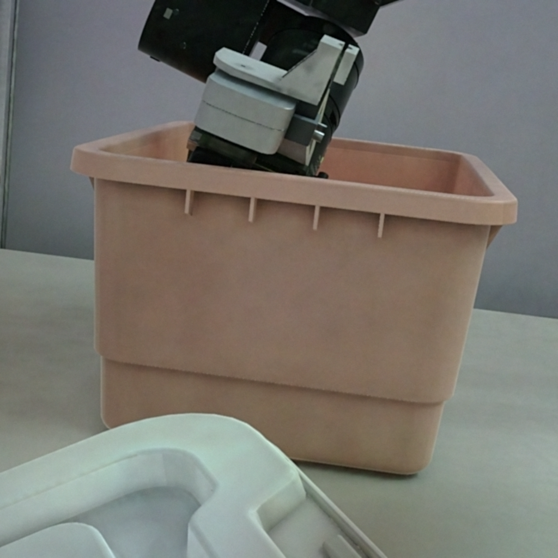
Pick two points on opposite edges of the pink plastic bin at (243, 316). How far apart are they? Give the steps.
Actual size ~ 18.2 cm
Edges: (94, 271), (470, 318)
Apparent size = sqrt((470 - 94)**2 + (318 - 271)**2) = 379 px
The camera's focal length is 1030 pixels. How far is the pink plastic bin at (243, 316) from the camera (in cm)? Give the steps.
Distance = focal length * actual size / apparent size = 1030 * 18.2 / 379 = 49.5 cm
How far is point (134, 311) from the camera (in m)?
0.503
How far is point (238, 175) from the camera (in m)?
0.469
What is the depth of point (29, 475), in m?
0.218
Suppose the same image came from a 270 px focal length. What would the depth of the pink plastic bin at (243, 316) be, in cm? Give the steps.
Distance = focal length * actual size / apparent size = 270 * 18.2 / 379 = 13.0 cm
